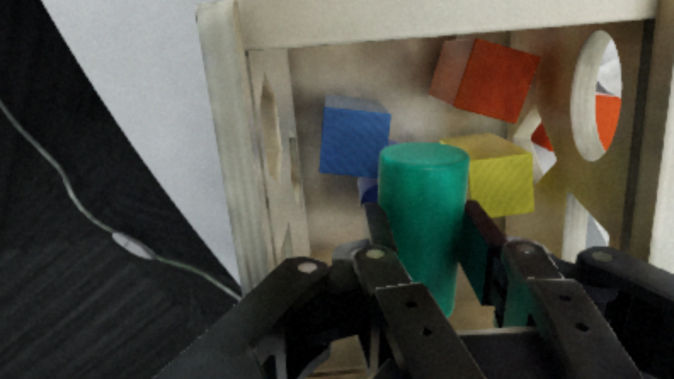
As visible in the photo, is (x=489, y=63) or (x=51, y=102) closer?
(x=489, y=63)

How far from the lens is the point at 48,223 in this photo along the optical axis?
1.034m

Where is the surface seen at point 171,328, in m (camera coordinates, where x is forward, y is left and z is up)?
(1.110, 0.398, -0.338)

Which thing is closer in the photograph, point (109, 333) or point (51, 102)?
point (51, 102)

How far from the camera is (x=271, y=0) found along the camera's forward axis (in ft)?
0.432

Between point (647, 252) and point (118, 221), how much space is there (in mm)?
1065

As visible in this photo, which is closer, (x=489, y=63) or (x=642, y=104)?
(x=642, y=104)

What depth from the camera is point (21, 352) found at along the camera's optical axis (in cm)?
112.9

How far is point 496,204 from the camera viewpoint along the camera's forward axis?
0.684 ft

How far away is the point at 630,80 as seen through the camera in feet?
0.475

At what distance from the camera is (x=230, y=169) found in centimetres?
13.4

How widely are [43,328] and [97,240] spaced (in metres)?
0.281

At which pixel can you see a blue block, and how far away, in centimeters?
[348,130], 19.9 centimeters

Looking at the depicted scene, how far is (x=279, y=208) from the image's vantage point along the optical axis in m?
0.175

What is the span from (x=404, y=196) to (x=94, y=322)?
3.841 ft

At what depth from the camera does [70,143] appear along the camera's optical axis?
3.224ft

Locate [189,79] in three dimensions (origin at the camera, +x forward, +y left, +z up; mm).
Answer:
(265, 83, 62)

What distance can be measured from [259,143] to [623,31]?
0.403ft
